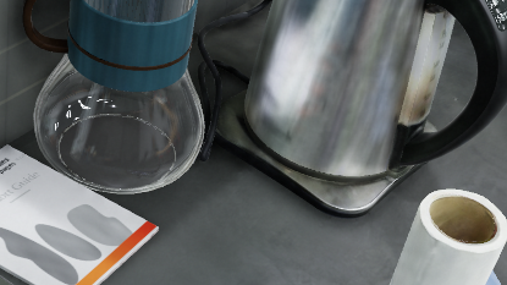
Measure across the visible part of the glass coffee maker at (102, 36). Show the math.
Actual size ≈ 11.8 cm
Endpoints: (24, 29), (191, 46)
Size in pixels = √((191 − 24)² + (46 − 29)²) = 168 px
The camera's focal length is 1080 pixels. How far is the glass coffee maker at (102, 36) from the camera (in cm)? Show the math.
Depth = focal length × actual size / size in pixels = 1080 × 11.8 / 168 = 75.9 cm
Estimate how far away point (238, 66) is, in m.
1.008
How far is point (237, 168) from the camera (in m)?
0.902
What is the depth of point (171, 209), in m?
0.847
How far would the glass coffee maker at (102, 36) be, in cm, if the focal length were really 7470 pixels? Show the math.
Depth = focal length × actual size / size in pixels = 7470 × 11.8 / 168 = 524.7 cm
